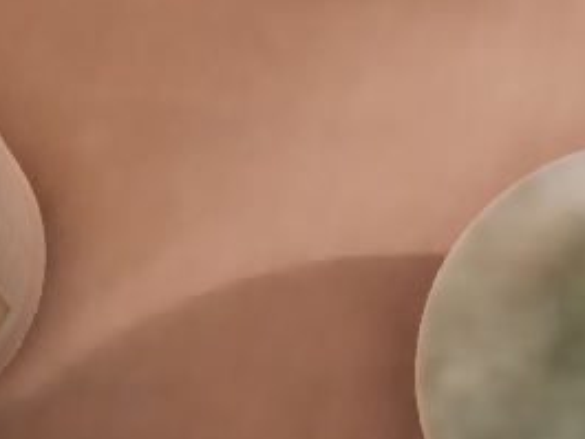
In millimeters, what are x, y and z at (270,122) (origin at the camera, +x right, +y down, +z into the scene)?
(-3, -12, 392)

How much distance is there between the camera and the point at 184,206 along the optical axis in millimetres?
390

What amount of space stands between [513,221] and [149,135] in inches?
2.63

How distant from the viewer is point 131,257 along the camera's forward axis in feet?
1.278

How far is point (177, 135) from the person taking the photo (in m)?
0.393

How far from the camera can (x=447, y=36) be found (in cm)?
39.3

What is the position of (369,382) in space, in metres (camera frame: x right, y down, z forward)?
(0.009, 0.020, 0.383)

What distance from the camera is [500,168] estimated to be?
15.29 inches

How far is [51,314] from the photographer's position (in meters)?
0.389

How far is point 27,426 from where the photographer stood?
385 millimetres

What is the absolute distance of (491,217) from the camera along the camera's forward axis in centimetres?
34.7

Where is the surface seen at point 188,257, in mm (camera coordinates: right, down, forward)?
(-13, 5, 389)

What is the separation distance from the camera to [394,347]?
38.4cm
